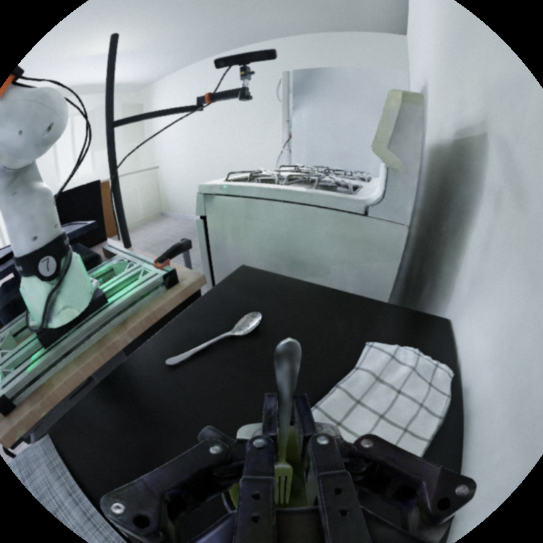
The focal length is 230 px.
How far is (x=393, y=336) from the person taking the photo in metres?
0.341

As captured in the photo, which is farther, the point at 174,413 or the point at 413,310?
the point at 413,310

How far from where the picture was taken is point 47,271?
0.778 ft

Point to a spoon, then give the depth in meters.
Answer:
(240, 329), 0.363 meters

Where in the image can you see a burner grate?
(343,181)

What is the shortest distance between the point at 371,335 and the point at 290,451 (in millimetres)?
238

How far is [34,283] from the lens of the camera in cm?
22.7

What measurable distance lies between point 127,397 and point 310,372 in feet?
0.859

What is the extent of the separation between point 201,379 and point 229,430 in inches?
3.38

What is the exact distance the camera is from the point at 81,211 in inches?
23.56

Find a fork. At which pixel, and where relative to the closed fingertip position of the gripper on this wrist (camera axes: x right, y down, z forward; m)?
(285,388), offset (0.000, -0.016, -0.005)

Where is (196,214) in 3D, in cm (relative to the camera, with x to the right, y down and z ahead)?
(-25.7, -19.6, 73.2)

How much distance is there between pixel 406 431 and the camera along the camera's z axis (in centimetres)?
17.9

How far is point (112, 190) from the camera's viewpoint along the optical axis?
0.566 meters

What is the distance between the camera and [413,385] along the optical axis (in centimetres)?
22.2

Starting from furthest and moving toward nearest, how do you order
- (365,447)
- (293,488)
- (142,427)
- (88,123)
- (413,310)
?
1. (413,310)
2. (88,123)
3. (142,427)
4. (293,488)
5. (365,447)

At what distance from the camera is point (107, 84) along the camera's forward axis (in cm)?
38.3

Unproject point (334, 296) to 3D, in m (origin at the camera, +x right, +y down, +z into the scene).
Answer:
(0.128, 0.051, 0.444)

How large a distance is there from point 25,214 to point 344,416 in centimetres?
52.6

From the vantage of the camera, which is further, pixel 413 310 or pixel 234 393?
pixel 413 310
